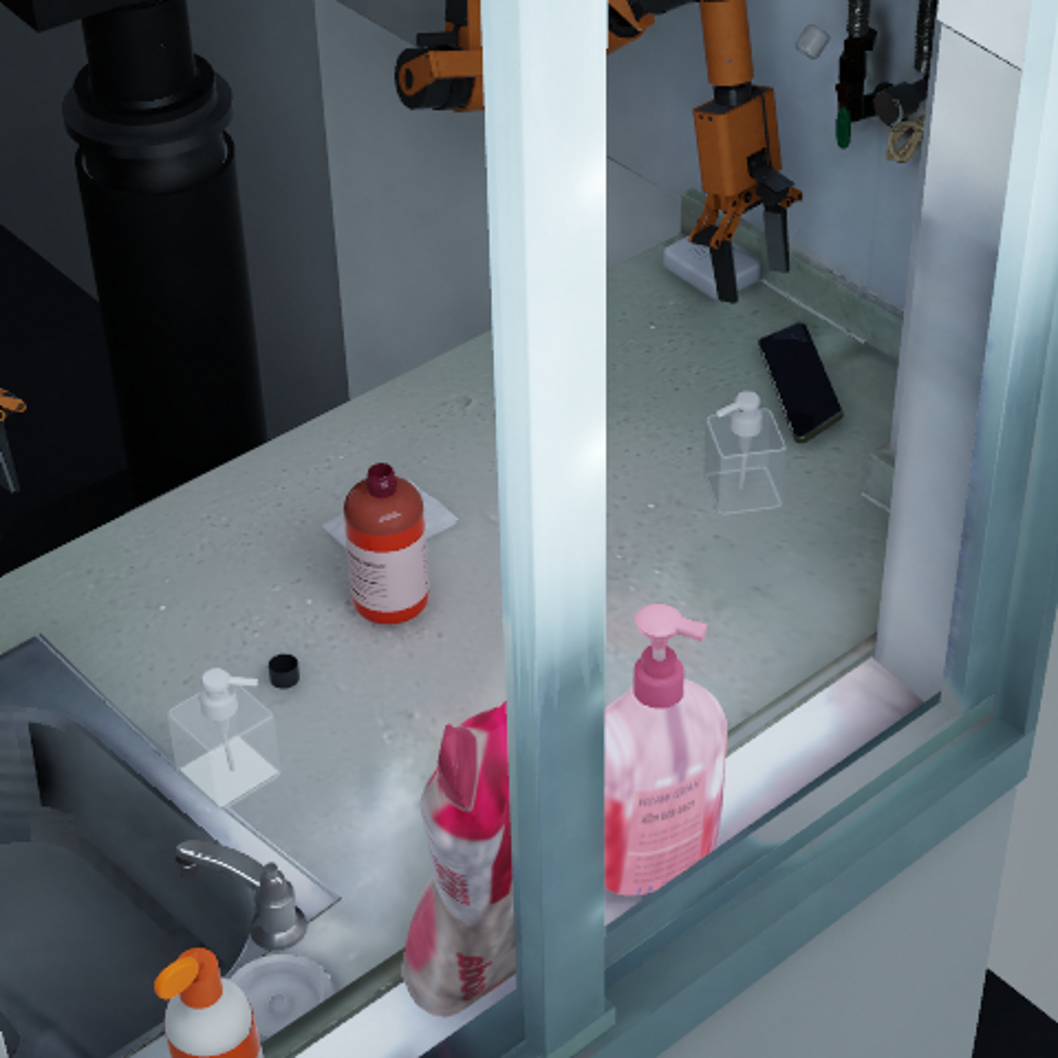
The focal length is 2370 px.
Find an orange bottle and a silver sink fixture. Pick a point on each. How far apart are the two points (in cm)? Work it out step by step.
Orange bottle: at (378, 514), depth ≈ 203.5 cm
Silver sink fixture: at (281, 915), depth ≈ 182.4 cm
Difference across the image ≈ 31.3 cm
Depth difference = 203.5 − 182.4 = 21.1 cm
Total distance = √(difference across the image² + depth difference²) = √(31.3² + 21.1²) = 37.7 cm
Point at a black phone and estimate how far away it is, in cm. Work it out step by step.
Position in the image: (803, 386)
Edge pixels: (775, 392), (826, 372)
Span in pixels = √((826 − 775)² + (392 − 372)²) = 55 px
Physical span ≈ 5.6 cm
Depth = focal length × physical span / span in pixels = 2370 × 5.6 / 55 = 241.3 cm
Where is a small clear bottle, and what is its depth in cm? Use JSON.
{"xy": [728, 455], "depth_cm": 219.5}
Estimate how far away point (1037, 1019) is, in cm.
282.3
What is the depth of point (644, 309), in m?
2.489
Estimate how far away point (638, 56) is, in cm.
253.5
